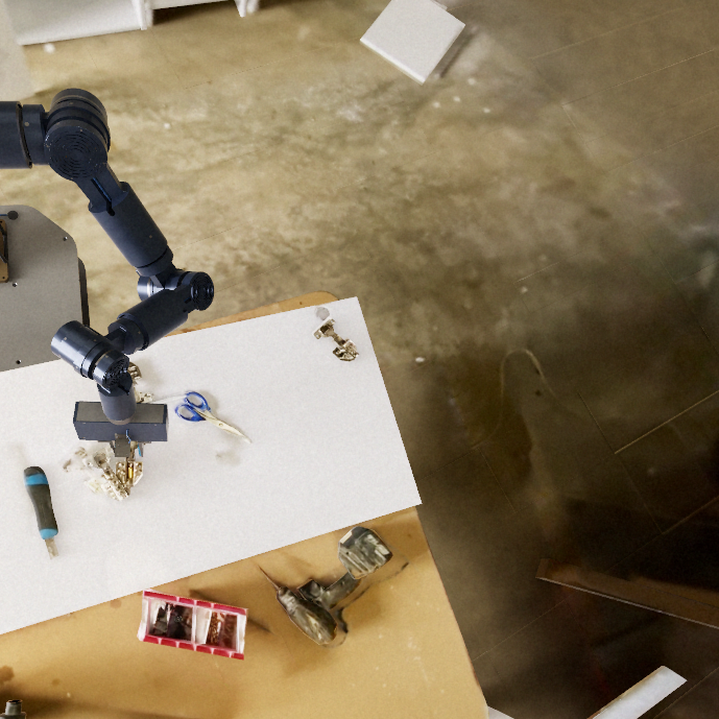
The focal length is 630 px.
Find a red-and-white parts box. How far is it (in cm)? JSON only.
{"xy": [195, 625], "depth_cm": 121.2}
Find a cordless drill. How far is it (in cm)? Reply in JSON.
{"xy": [356, 552], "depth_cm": 130.2}
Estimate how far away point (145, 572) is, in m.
1.26
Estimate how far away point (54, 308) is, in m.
1.77
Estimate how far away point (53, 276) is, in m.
1.80
